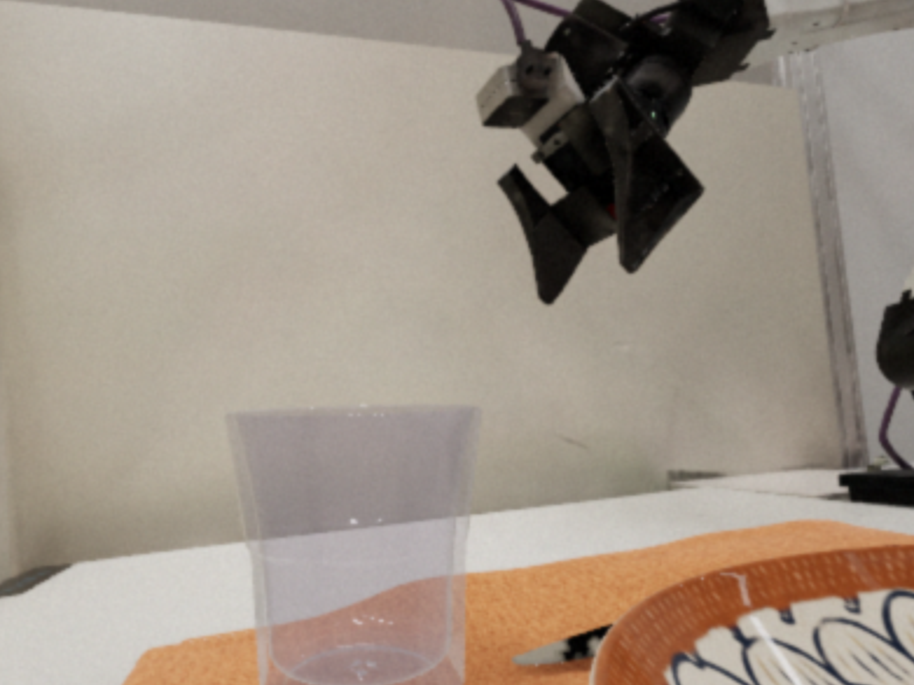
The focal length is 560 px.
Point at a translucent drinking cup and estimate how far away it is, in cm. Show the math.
Pixel: (386, 571)
Edges: (252, 572), (465, 564)
Span in pixels = sqrt((465 - 252)^2 + (572 - 564)^2) = 213 px
Real span ≈ 6.4 cm
Distance from the camera = focal length * real span / span in pixels = 560 * 6.4 / 213 = 16.8 cm
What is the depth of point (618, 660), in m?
0.115
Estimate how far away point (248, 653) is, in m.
0.215
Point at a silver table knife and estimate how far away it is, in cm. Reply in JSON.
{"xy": [578, 651], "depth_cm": 19.2}
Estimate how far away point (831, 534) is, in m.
0.276
